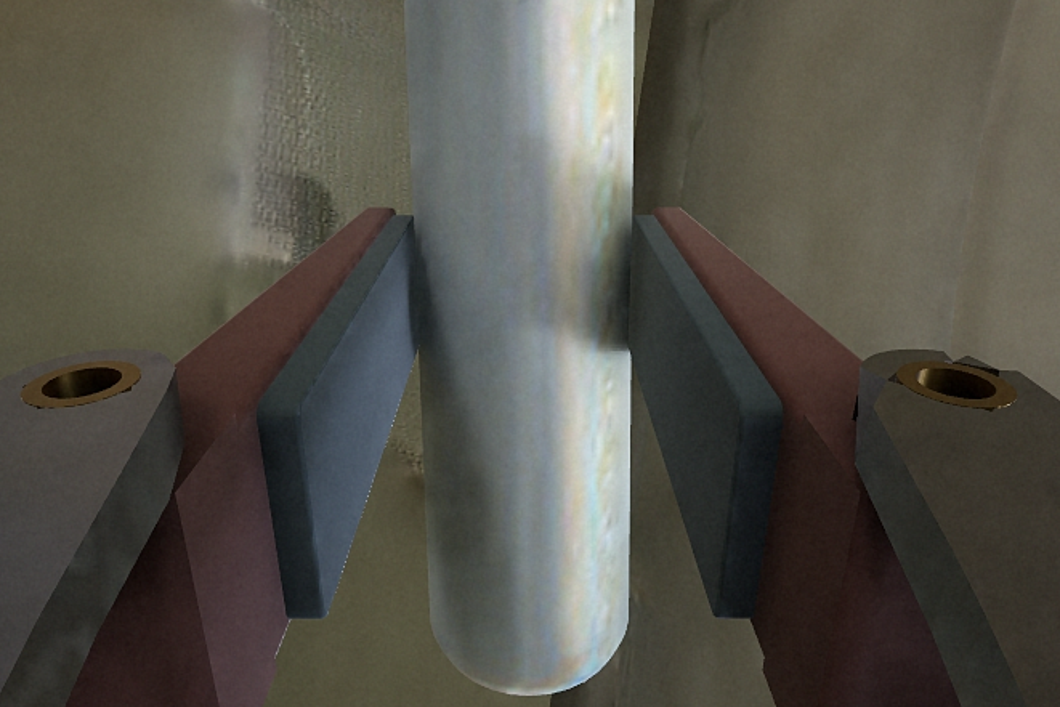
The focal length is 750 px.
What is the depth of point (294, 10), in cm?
20.5
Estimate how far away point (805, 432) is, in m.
0.05
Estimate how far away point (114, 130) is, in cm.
18.9
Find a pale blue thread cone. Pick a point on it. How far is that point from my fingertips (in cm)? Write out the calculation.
Where the fingertips would meet: at (523, 280), depth ≈ 10.9 cm
Pale blue thread cone: at (502, 303), depth ≈ 9.8 cm
Ahead = object depth − fingertip depth = 9.8 − 10.9 = -1.1 cm
Right of the fingertips ≈ -0.3 cm
Down from the fingertips ≈ 0.4 cm
Distance = √(ahead² + right² + down²) = √((-1.1)² + (-0.3)² + 0.4²) = 1.2 cm
